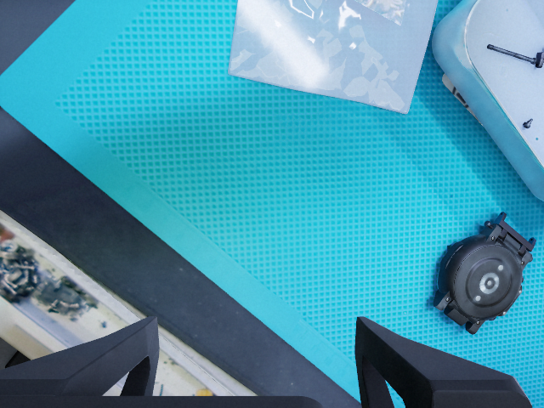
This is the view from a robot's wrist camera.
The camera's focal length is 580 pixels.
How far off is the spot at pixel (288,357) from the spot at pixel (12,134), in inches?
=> 6.7 in
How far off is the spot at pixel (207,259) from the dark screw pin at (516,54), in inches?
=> 7.2 in
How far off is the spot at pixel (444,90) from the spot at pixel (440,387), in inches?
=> 8.1 in
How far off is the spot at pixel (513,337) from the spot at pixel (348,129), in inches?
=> 6.2 in
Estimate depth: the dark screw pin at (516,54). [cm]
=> 28.9 cm
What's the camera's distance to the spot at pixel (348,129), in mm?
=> 281 mm
